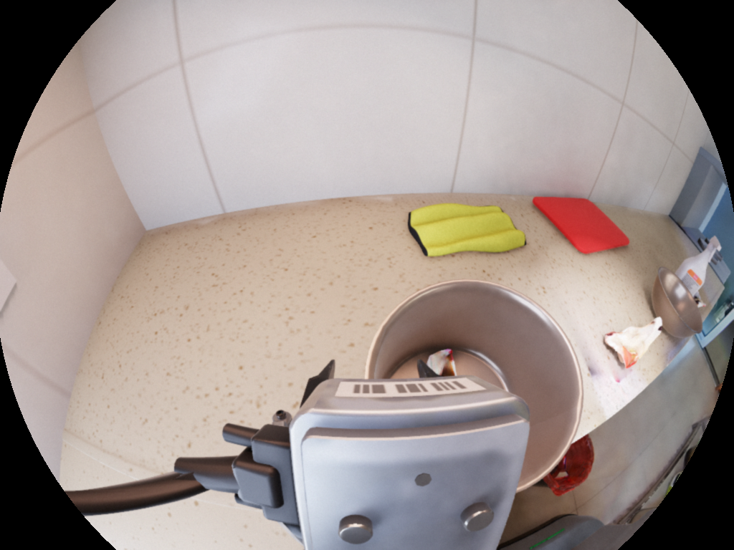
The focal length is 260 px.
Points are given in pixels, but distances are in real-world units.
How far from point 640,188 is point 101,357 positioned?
187.7 centimetres

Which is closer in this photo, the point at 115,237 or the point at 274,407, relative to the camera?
the point at 274,407

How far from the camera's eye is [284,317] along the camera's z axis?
37.8 centimetres

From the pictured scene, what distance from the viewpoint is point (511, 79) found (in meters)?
0.401

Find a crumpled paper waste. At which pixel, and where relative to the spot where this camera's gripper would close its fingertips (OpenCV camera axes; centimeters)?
[625, 345], offset (46.8, 6.6, 10.5)

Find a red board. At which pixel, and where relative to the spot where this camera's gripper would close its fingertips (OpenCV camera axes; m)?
(585, 220), offset (0.643, -0.224, 0.373)

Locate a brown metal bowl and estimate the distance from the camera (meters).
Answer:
[656, 296], 0.322 meters

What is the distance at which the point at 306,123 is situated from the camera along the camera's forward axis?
1.514 feet

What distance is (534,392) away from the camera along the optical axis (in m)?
0.236

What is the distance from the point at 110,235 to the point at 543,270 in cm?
101.8

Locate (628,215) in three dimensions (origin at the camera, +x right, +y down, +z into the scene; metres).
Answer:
(1.103, -0.253, 0.657)

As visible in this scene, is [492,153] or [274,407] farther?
[492,153]

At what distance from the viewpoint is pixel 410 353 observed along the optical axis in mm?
329

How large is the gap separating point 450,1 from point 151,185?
0.811 metres

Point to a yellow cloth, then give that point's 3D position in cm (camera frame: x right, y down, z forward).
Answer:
(454, 230), at (17.5, -8.9, 48.7)

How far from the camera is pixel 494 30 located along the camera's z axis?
0.314 meters

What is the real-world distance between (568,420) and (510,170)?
0.640m

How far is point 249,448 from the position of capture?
1.62 inches

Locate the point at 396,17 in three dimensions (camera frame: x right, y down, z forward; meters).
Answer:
(0.055, -0.487, 0.308)

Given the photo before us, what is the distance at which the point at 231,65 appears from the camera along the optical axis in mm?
333

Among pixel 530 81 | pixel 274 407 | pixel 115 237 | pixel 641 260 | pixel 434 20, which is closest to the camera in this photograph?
pixel 274 407
